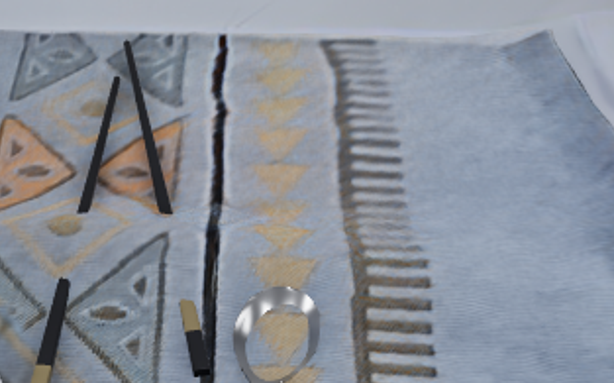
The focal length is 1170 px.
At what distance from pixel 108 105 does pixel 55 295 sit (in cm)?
13.6

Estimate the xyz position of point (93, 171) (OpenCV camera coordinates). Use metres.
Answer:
(-0.101, -0.009, 0.546)

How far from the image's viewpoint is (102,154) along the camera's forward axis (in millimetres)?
559

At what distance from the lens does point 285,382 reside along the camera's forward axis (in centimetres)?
45.5

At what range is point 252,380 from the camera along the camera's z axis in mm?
454

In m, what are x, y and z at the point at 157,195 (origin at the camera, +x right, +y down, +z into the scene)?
(-0.068, 0.002, 0.534)

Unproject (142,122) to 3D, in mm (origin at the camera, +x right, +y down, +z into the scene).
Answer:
(-82, -34, 577)

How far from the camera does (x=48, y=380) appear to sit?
448 mm

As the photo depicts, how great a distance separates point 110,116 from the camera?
58.1cm

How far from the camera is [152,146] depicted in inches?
22.11

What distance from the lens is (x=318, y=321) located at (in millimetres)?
474

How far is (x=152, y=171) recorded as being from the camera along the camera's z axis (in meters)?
0.55

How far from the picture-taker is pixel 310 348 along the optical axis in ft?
1.53
